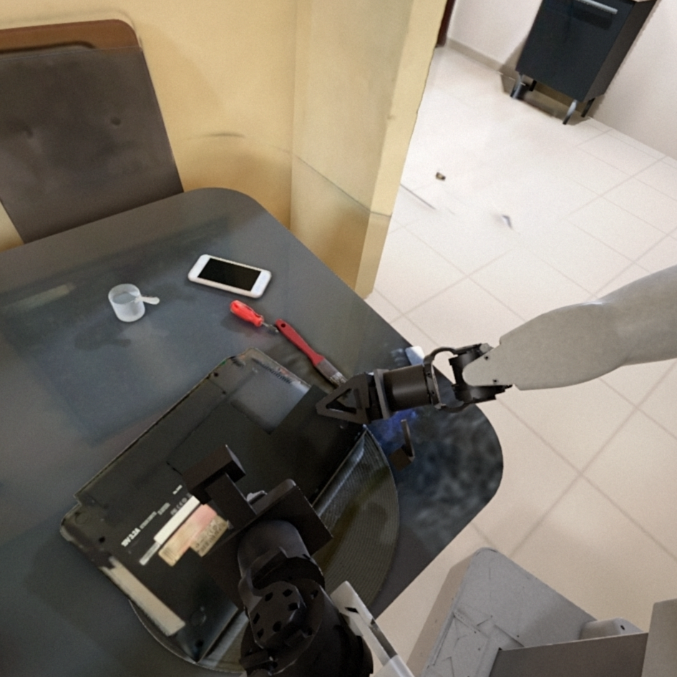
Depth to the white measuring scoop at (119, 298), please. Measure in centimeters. 75.4 cm
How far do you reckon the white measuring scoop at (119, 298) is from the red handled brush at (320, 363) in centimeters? 37.1 cm
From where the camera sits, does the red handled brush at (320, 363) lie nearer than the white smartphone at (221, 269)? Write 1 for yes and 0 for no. 1
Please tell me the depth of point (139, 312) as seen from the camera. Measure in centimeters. 74.5 cm
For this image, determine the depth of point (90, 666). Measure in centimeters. 46.1 cm
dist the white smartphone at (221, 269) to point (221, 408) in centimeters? 33.3 cm
